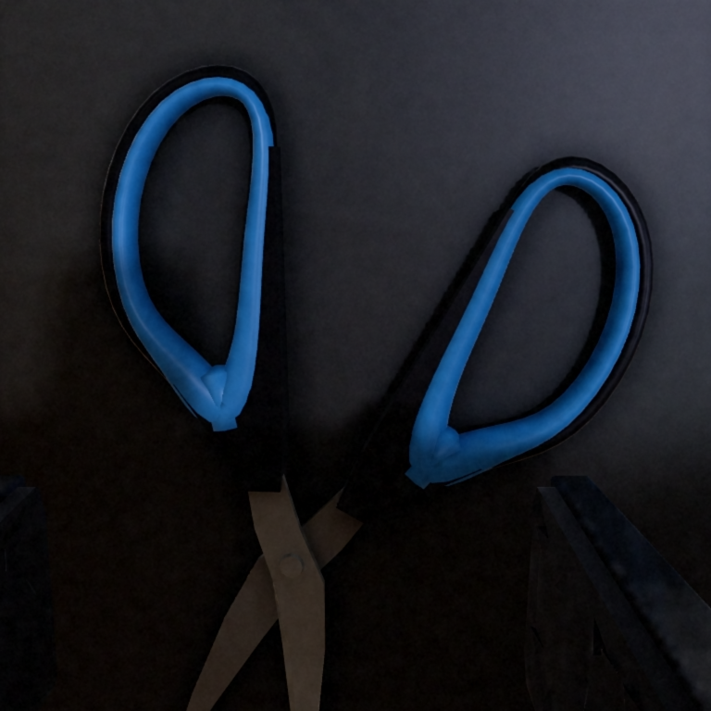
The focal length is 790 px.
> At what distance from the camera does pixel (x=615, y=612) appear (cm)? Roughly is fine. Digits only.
6
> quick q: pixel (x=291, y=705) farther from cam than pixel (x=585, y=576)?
yep
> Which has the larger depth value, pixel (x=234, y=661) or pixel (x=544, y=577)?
pixel (x=234, y=661)
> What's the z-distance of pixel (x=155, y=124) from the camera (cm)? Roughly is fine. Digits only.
14
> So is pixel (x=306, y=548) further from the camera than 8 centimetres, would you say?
yep
